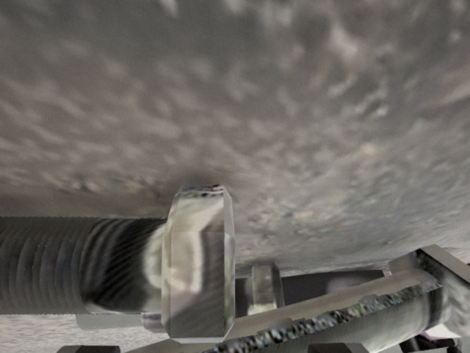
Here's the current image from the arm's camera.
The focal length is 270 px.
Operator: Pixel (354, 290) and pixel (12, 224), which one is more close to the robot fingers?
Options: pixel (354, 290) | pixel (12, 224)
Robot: pixel (12, 224)
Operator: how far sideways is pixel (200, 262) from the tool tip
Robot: Left by 0.007 meters
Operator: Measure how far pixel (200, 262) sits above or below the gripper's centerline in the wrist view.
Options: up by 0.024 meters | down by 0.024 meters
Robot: up by 0.024 meters
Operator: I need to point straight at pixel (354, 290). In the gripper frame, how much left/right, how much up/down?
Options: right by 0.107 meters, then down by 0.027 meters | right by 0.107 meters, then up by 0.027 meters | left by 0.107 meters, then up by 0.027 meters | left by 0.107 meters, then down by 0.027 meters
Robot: right by 0.107 meters, then down by 0.027 meters
